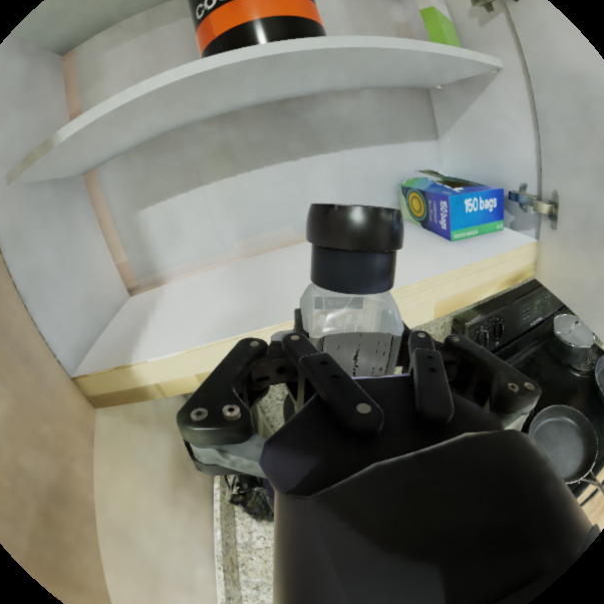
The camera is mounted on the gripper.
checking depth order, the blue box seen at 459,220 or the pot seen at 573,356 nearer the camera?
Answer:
the blue box
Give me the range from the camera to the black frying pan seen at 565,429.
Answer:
46.7 cm
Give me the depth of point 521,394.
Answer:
7.4 cm
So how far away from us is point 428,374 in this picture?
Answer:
8.6 cm
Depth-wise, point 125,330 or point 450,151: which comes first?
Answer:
point 125,330
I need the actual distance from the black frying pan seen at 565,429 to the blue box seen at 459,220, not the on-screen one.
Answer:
78.2 cm
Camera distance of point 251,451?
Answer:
7.1 cm
